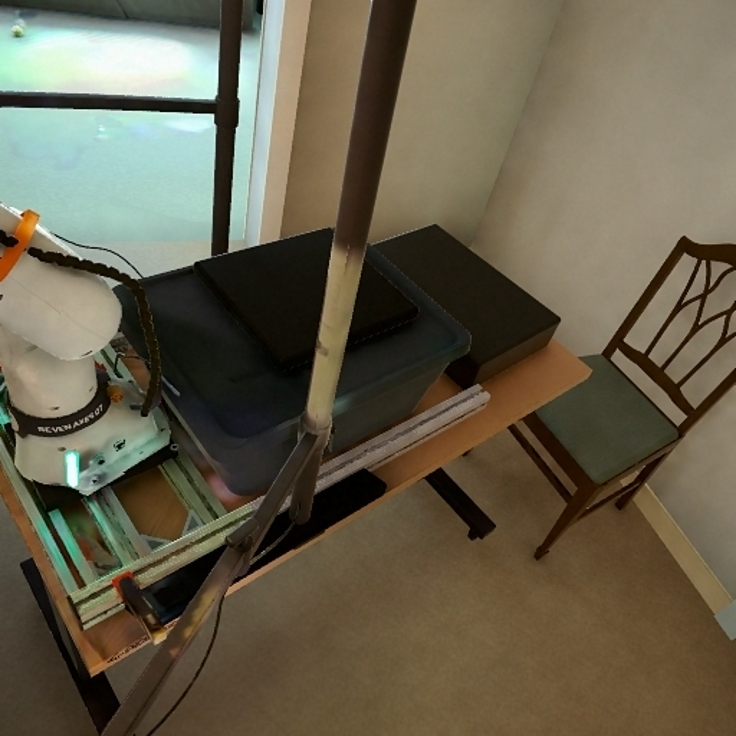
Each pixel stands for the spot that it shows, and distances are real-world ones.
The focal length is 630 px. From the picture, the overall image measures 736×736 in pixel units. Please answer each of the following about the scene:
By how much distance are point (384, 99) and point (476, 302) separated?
925mm

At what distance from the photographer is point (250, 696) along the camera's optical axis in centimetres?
156.2

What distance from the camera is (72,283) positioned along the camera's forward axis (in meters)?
0.676

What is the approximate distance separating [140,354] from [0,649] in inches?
40.80

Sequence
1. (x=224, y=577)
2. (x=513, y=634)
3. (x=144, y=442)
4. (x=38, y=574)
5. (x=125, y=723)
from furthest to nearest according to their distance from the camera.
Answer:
(x=513, y=634) > (x=38, y=574) > (x=144, y=442) > (x=224, y=577) > (x=125, y=723)

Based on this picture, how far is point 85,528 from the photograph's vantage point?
0.949m

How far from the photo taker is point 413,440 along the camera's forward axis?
1.163 m

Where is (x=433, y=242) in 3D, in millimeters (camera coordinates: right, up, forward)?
(160, 308, 1547)

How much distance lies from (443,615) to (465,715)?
26.2cm

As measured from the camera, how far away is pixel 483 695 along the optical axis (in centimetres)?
168.3

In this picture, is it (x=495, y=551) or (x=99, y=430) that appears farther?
(x=495, y=551)

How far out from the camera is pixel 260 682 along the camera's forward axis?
159.1 centimetres

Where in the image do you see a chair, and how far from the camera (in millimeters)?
[580,417], 1876 millimeters

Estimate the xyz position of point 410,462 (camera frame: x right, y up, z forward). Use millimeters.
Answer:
(78, -174, 1167)

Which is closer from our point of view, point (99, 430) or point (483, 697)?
point (99, 430)

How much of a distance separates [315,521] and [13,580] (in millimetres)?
1100

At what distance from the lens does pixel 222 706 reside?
1533 mm

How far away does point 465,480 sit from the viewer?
2.191 metres
